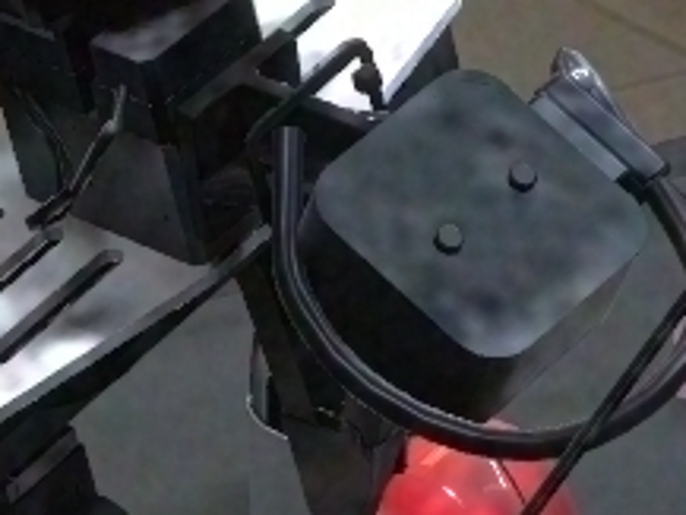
Looking at this photo, what's the depth of the surface at (x=491, y=431) (inches)? Leave out the unit.
37.4
Depth estimate for the surface at (x=105, y=146), please. (in inches) Leave out the unit.
38.8
Please report the distance between the lens and the surface at (x=554, y=83). (in inches) Leave out the unit.
39.1
How far is the surface at (x=614, y=165) from the surface at (x=105, y=146) (inches)? Leave out the unit.
3.5
In the actual world, the surface at (x=554, y=83) is how far from the surface at (x=301, y=254) (inches)? Leave out the unit.
2.3
How far would I have to move to get from the surface at (x=491, y=431) to the surface at (x=80, y=112) in a straight line (inches)? Leave out the unit.
4.3
How far is the surface at (x=80, y=112) from me, looking through this camera (inches)? Leave out the unit.
39.7
what depth is the surface at (x=614, y=165) at
(in inches) Leave out the unit.
38.8
